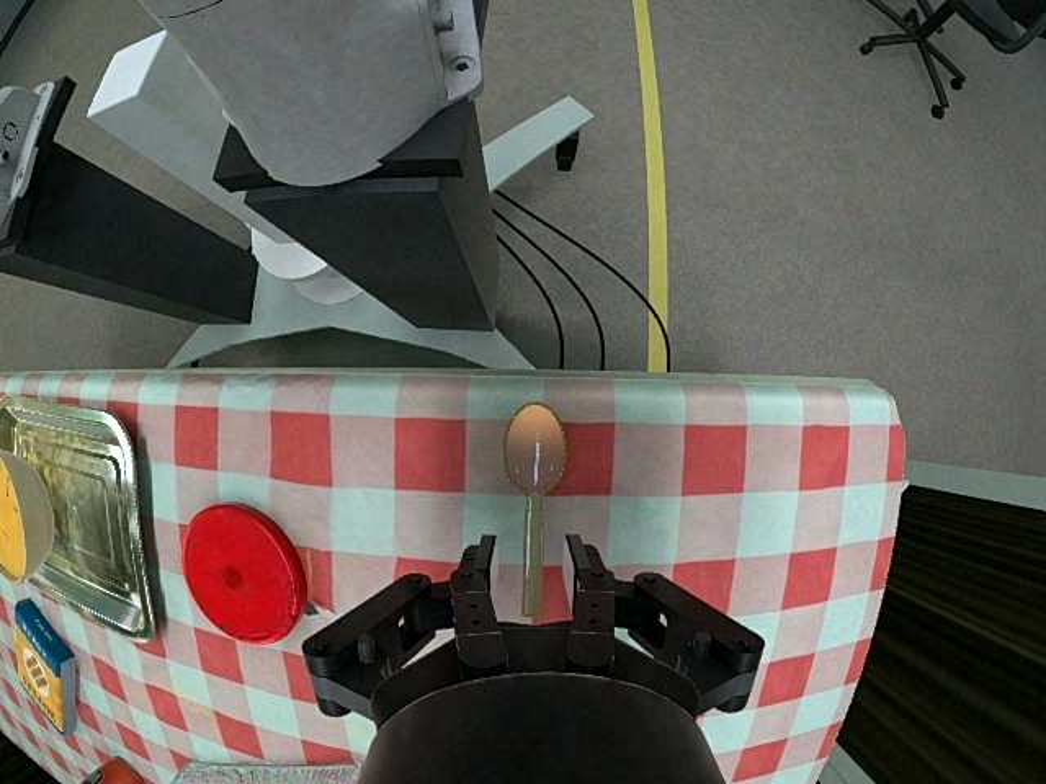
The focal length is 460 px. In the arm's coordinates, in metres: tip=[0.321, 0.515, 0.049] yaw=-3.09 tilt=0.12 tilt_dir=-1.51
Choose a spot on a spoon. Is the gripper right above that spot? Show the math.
Spoon: at (530, 453)
Where the gripper would land: (529, 531)
Offset right in the image ≈ 0.000 m
Offset up in the image ≈ 0.043 m
Image right, in the arm's axes = (cos(yaw), sin(yaw)) = (cos(-3.09), sin(-3.09)) = (-0.999, -0.052)
Image up, in the arm's axes = (-sin(yaw), cos(yaw)) = (0.052, -0.999)
Move = offset right × image right + offset up × image up = 0.000 × (-0.999, -0.052) + 0.043 × (0.052, -0.999) = (0.002, -0.043) m
New position = tip + move = (0.321, 0.515) + (0.002, -0.043) = (0.323, 0.472) m
Distance to move = √(0.002² + (-0.043)²) = 0.043 m
Lined up (within 0.02 m)? 0.043 ≥ 0.02, so no
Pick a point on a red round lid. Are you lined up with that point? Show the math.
Red round lid: at (242, 569)
Where the gripper would land: (529, 531)
Offset right in the image ≈ -0.178 m
Offset up in the image ≈ -0.033 m
Image right, in the arm's axes = (cos(yaw), sin(yaw)) = (cos(-3.09), sin(-3.09)) = (-0.999, -0.052)
Image up, in the arm's axes = (-sin(yaw), cos(yaw)) = (0.052, -0.999)
Move = offset right × image right + offset up × image up = -0.178 × (-0.999, -0.052) + (-0.033) × (0.052, -0.999) = (0.176, 0.042) m
New position = tip + move = (0.321, 0.515) + (0.176, 0.042) = (0.497, 0.557) m
Distance to move = √(0.176² + 0.042²) = 0.181 m
Lined up (within 0.02 m)? 0.181 ≥ 0.02, so no
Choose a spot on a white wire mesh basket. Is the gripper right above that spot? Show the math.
White wire mesh basket: at (281, 768)
Where the gripper would land: (529, 531)
Offset right in the image ≈ -0.192 m
Offset up in the image ≈ -0.217 m
Image right, in the arm's axes = (cos(yaw), sin(yaw)) = (cos(-3.09), sin(-3.09)) = (-0.999, -0.052)
Image up, in the arm's axes = (-sin(yaw), cos(yaw)) = (0.052, -0.999)
Move = offset right × image right + offset up × image up = -0.192 × (-0.999, -0.052) + (-0.217) × (0.052, -0.999) = (0.181, 0.227) m
New position = tip + move = (0.321, 0.515) + (0.181, 0.227) = (0.502, 0.742) m
Distance to move = √(0.181² + 0.227²) = 0.290 m
Lined up (within 0.02 m)? 0.290 ≥ 0.02, so no
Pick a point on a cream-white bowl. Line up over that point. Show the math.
Cream-white bowl: at (41, 515)
Where the gripper would land: (529, 531)
Offset right in the image ≈ -0.392 m
Offset up in the image ≈ -0.023 m, after correcting for the viewing angle (in raw pixels, the point is above the landing spot)
Image right, in the arm's axes = (cos(yaw), sin(yaw)) = (cos(-3.09), sin(-3.09)) = (-0.999, -0.052)
Image up, in the arm's axes = (-sin(yaw), cos(yaw)) = (0.052, -0.999)
Move = offset right × image right + offset up × image up = -0.392 × (-0.999, -0.052) + (-0.023) × (0.052, -0.999) = (0.390, 0.043) m
New position = tip + move = (0.321, 0.515) + (0.390, 0.043) = (0.711, 0.558) m
Distance to move = √(0.390² + 0.043²) = 0.392 m
Lined up before moving (within 0.02 m)? 0.392 ≥ 0.02, so no
